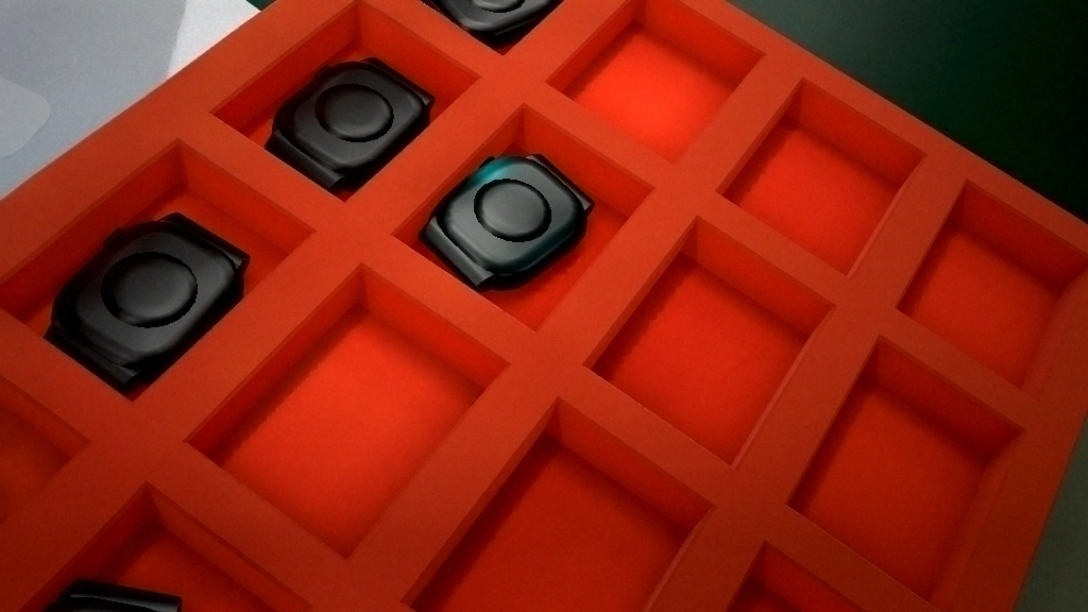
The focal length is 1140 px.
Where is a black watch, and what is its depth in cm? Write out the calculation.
Location: (474, 222)
Endpoints: (464, 178), (551, 265)
Size in the image = √((551 − 464)² + (265 − 178)²) = 123 px
True size ≈ 3.9 cm
Distance from the camera = focal length × true size ÷ size in the image = 1140 × 3.9 ÷ 123 = 36.1 cm
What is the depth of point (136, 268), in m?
0.313
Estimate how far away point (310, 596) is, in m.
0.269
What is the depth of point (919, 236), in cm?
38.4
